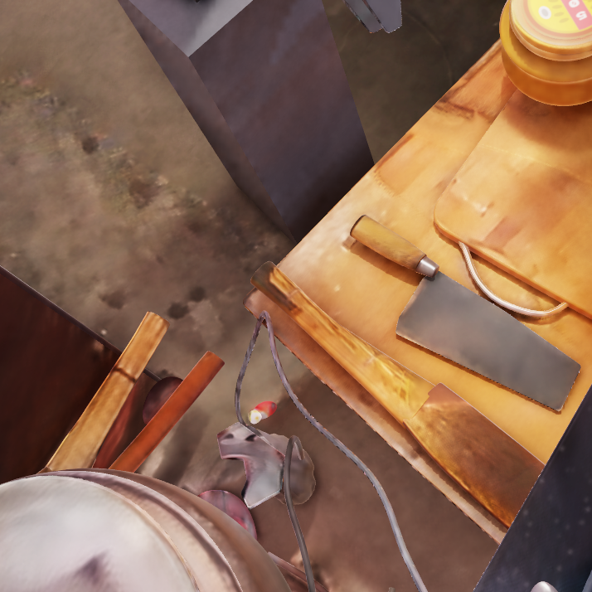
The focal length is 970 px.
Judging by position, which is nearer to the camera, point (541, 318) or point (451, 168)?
point (541, 318)

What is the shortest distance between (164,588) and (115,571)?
38mm

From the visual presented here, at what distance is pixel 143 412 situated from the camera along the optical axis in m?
1.09

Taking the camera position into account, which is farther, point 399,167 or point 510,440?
point 399,167

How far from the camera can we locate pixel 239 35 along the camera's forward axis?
0.87m

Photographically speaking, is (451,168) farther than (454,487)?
Yes

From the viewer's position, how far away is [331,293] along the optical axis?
0.99 m

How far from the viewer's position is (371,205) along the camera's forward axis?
1017 mm

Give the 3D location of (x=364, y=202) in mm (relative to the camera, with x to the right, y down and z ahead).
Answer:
(72, -98, 1019)

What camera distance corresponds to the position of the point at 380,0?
2.042 feet

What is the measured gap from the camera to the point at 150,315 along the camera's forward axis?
1.06m

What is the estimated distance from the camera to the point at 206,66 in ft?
2.86

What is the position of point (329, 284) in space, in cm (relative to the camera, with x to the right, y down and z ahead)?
(3.5, -1.2, 99.8)

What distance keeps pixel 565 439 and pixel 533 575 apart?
3.70 inches

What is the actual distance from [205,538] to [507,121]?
0.53 meters

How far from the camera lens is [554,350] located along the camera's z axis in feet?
3.02

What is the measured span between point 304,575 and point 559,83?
0.61 metres
